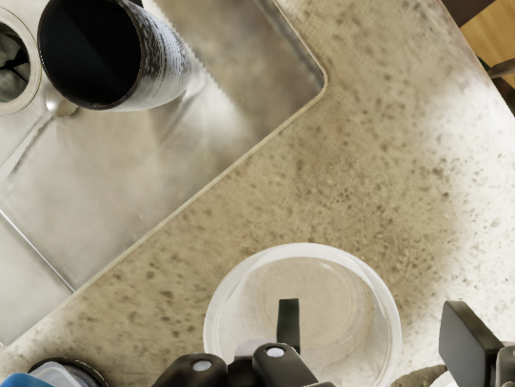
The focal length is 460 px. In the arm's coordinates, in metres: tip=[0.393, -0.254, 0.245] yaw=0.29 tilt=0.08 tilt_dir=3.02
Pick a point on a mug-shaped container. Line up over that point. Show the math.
Mug-shaped container: pixel (130, 52)
Spot straight below the gripper: (343, 216)
Error right in the picture ≈ -0.217 m
Error up in the picture ≈ 0.140 m
Picture right, in the arm's axes = (cos(yaw), sin(yaw)) = (cos(0.29), sin(0.29)) = (0.958, 0.286)
Picture up, in the arm's axes = (-sin(yaw), cos(yaw)) = (-0.286, 0.958)
Move = error right × picture right + error up × picture up = -0.217 × (0.958, 0.286) + 0.140 × (-0.286, 0.958) = (-0.248, 0.072) m
Goal = tip + move = (0.393, -0.254) + (-0.248, 0.072) = (0.145, -0.182) m
Length of the move = √((-0.248)² + 0.072²) = 0.258 m
Lined up before moving (within 0.02 m)? 0.258 ≥ 0.02, so no
